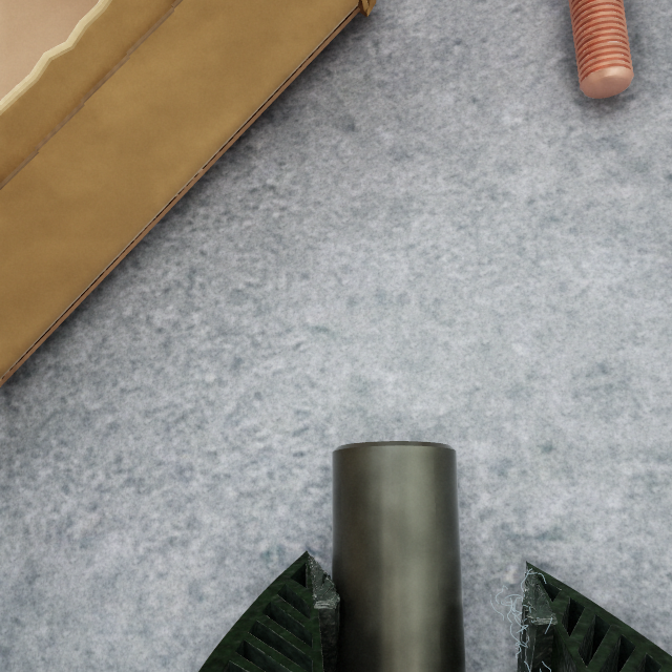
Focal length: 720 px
Please verify whether the lens is less than 20 centimeters from the copper bolt at <592, 18>.
yes
I need to know if the dark sleeve at <385, 532> is closer than 7 centimeters to the camera.
no
At what distance from the camera does the surface at <420, 152> appear in centimetres? Tell me briefly.
The surface at <420, 152> appears at a camera distance of 14.6 centimeters.
What distance is there between the surface at <515, 660> and the copper bolt at <592, 18> in centimetres? Tell me briefly.
From the surface at <515, 660> to the copper bolt at <592, 18> it is 11.5 centimeters.
What's the distance from my viewpoint to the surface at <381, 589> in centimetres? Tell me briefly.
Seen from the camera, the surface at <381, 589> lies at a depth of 9.2 centimeters.
How much distance separates the camera from the surface at <365, 279> in centimetres? Tell me briefly.
Looking through the camera, the surface at <365, 279> is about 14.1 centimeters away.
